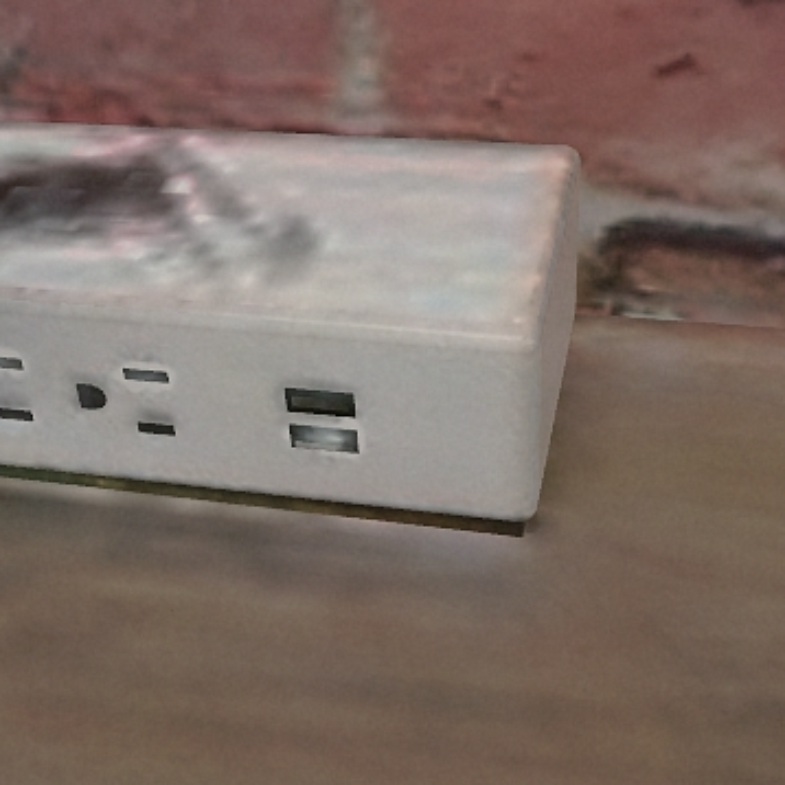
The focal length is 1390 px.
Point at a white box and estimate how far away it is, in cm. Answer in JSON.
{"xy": [110, 251], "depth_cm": 26.8}
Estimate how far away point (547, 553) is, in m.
0.261
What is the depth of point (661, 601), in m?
0.250
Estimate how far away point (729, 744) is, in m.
0.225
